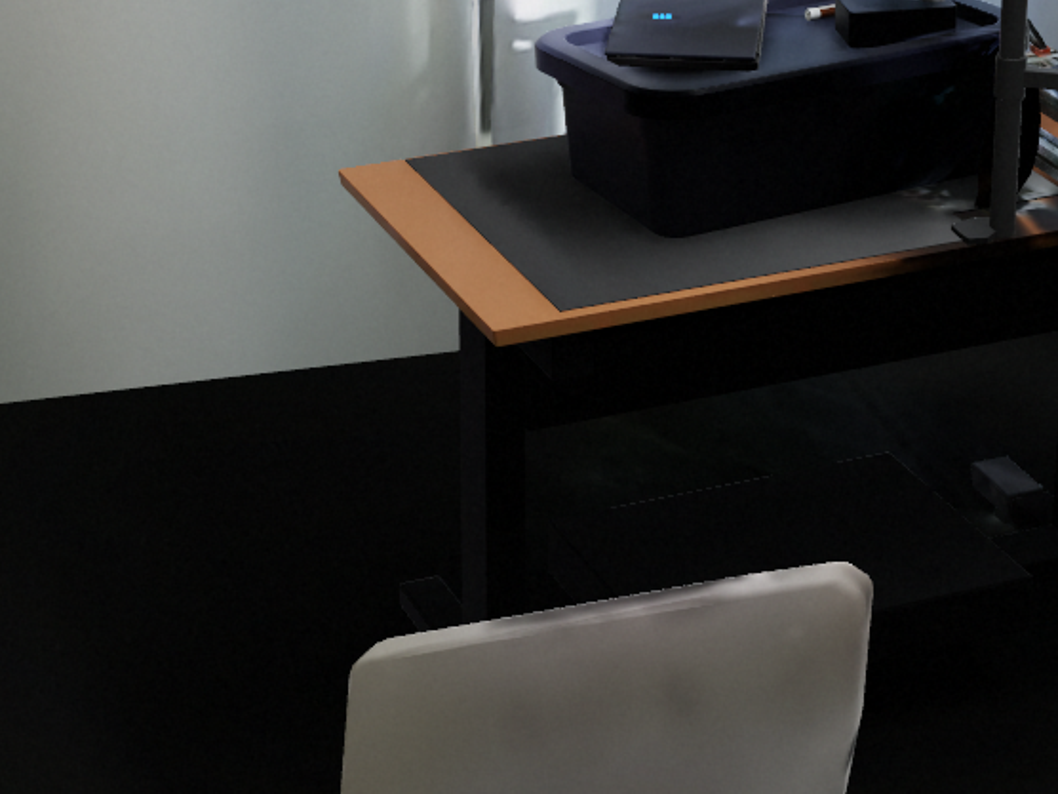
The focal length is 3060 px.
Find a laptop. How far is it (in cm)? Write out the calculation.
Location: (710, 12)
Endpoints: (612, 22), (762, 29)
Size in pixels = √((762 - 612)² + (29 - 22)²) = 150 px
True size ≈ 21.4 cm
Distance = focal length × true size / size in pixels = 3060 × 21.4 / 150 = 436.6 cm
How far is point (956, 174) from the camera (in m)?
4.42
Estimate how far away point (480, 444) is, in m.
4.34
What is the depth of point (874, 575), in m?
4.56
